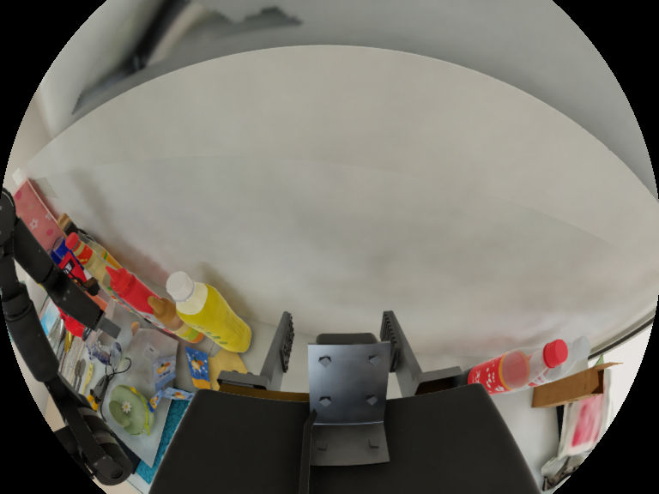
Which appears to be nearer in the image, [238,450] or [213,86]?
[238,450]

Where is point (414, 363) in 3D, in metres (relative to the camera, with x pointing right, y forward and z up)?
(0.047, 0.109, -0.064)

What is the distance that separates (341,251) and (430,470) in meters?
0.154

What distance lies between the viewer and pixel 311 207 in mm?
149

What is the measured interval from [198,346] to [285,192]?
38.6 cm

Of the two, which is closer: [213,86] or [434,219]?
[213,86]

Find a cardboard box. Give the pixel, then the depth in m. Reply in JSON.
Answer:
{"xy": [541, 394], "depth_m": 0.249}

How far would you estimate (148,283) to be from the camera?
1.445 ft

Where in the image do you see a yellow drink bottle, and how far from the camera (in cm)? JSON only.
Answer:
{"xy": [222, 324], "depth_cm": 27.2}

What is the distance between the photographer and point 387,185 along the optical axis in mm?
123

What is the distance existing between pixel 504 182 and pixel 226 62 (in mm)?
159

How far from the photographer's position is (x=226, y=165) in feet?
0.442

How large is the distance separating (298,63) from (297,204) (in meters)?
0.090

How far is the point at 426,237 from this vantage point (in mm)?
147

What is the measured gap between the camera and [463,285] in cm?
17.9

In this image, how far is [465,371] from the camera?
306mm

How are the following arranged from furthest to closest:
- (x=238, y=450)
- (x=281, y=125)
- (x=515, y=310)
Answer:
(x=515, y=310) → (x=281, y=125) → (x=238, y=450)

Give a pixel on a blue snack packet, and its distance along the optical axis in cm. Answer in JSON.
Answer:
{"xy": [166, 364], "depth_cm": 30.4}

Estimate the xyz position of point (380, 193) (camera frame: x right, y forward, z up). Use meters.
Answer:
(0.030, 0.128, 0.031)

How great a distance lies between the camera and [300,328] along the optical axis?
37.7 cm
